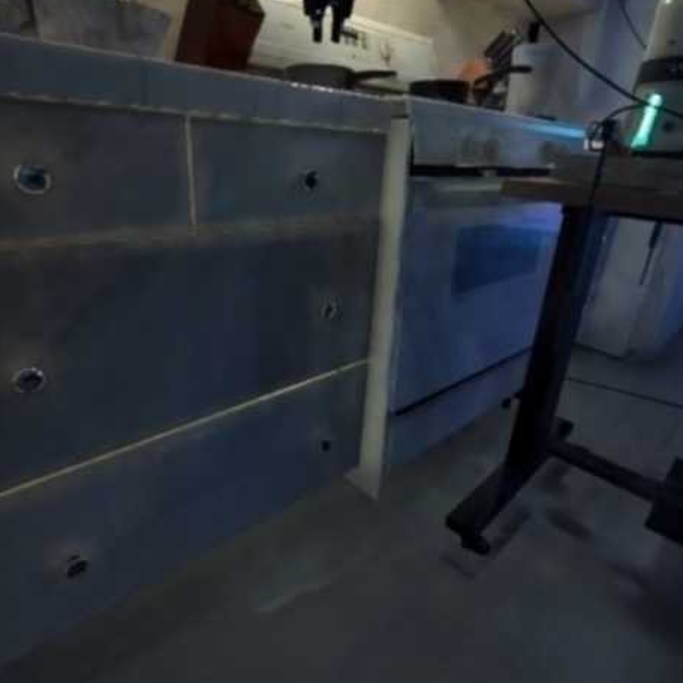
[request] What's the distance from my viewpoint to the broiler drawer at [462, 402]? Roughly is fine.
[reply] 1.23 m.
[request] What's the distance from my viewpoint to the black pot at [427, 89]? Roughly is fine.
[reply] 1.30 m.
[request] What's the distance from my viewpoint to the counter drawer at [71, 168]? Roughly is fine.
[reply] 0.53 m.
